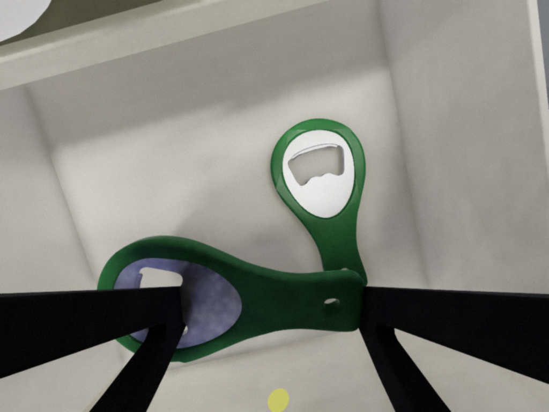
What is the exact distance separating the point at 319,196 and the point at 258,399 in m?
0.10

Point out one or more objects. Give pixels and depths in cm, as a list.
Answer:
- green bottle opener [235,309]: 7.1 cm

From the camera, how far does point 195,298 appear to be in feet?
0.23

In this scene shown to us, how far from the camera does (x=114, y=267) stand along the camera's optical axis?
0.218ft

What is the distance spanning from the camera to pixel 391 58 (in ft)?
0.33

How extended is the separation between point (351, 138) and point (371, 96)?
1.05 inches

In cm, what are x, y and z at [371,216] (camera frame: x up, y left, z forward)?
(-0.6, -5.4, 11.0)

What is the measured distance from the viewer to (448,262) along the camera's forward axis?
9.5cm

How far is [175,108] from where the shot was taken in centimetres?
10.5

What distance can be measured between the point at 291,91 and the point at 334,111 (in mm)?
25

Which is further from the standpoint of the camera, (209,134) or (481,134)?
(209,134)

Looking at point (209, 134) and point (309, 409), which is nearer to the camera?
point (309, 409)

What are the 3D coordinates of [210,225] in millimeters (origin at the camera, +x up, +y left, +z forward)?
(-11, 36, 111)

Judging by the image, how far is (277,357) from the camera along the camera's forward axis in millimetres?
110

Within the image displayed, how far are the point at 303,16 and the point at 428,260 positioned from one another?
145 millimetres

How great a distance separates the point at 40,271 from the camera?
9.1 centimetres

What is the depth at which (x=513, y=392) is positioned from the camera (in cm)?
7.0

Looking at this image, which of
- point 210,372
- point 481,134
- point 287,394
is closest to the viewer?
point 481,134
